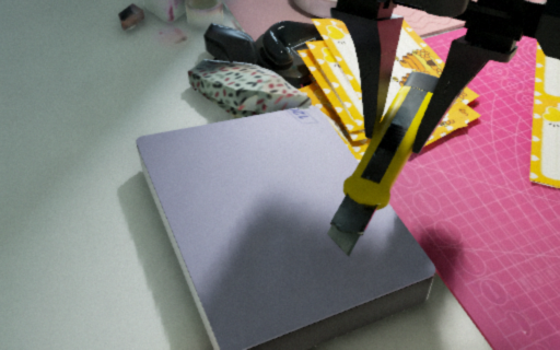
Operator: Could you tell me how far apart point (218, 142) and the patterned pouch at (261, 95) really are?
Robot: Estimated: 0.057 m.
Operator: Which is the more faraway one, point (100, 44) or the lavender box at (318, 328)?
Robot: Point (100, 44), it's more distant.
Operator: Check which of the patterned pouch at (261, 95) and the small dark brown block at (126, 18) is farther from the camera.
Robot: My answer is the small dark brown block.
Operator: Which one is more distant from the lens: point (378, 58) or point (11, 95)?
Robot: Point (11, 95) sits farther back.
